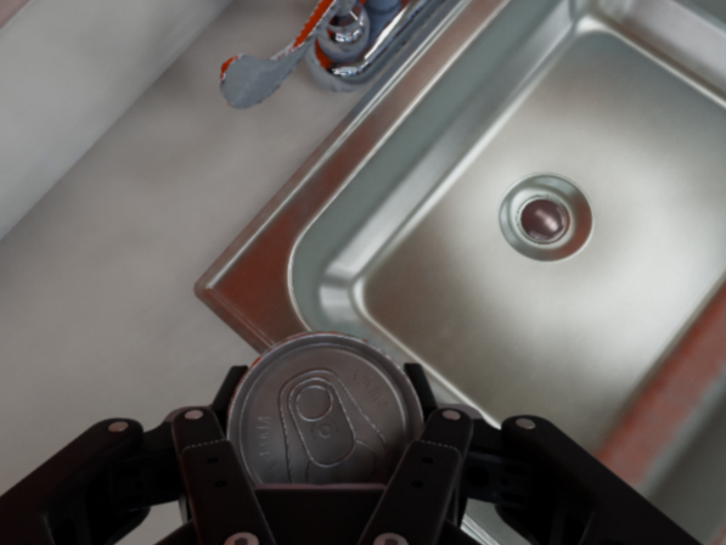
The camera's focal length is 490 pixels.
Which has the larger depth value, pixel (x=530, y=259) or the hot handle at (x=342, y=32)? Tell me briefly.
Pixel (x=530, y=259), by depth.
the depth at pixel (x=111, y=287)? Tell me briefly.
Estimated at 12.5 inches.
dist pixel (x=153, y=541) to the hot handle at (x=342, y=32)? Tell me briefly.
Looks like 13.1 inches.
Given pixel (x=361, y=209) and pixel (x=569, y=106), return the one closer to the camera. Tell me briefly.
That's pixel (x=361, y=209).
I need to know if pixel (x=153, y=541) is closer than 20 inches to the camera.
yes
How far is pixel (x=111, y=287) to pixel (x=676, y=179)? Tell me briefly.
About 18.3 inches, straight-line.
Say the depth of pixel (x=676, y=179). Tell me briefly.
Depth: 17.5 inches.
